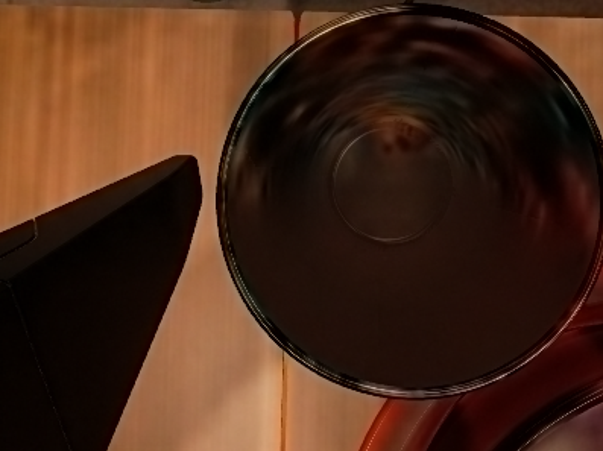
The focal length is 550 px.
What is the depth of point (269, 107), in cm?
11.4
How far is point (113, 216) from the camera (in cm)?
7.8
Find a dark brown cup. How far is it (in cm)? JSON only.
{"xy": [453, 192], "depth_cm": 19.5}
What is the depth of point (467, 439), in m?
0.118
